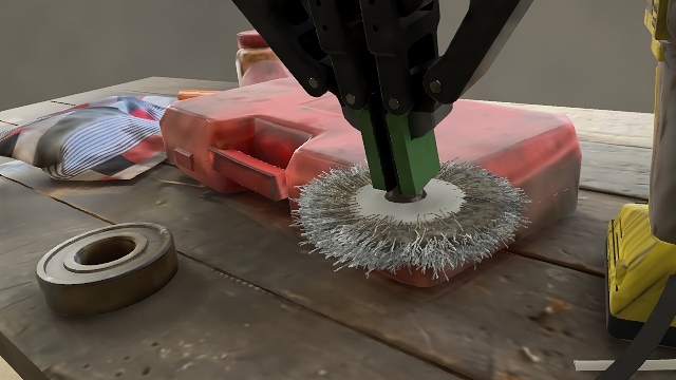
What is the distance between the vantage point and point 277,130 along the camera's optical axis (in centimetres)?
55.9

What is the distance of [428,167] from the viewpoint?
225mm

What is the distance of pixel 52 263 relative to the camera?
17.69 inches

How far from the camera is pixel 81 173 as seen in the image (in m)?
0.730

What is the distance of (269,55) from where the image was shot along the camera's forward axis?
0.829 meters

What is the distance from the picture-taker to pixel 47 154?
0.751 m

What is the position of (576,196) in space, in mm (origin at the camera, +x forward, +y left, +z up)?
(467, -211, -6)

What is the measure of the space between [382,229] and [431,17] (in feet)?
0.269

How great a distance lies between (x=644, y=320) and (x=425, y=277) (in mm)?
138

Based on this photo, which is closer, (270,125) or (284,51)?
(284,51)

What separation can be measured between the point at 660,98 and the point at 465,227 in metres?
0.191

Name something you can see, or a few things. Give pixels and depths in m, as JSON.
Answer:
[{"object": "crumpled striped cloth rag", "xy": [83, 141], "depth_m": 0.770}, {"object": "metal bearing ring", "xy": [121, 250], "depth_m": 0.486}, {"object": "round grey wire brush wheel", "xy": [400, 222], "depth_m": 0.209}]

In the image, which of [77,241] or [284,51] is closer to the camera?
[284,51]

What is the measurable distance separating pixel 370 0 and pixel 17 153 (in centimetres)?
71.4

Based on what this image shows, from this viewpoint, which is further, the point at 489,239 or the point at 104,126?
the point at 104,126

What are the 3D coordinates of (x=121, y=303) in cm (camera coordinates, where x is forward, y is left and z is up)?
(42.2, 17.2, -9.1)

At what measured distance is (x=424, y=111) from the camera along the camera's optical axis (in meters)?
0.199

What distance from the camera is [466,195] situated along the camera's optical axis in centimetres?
23.1
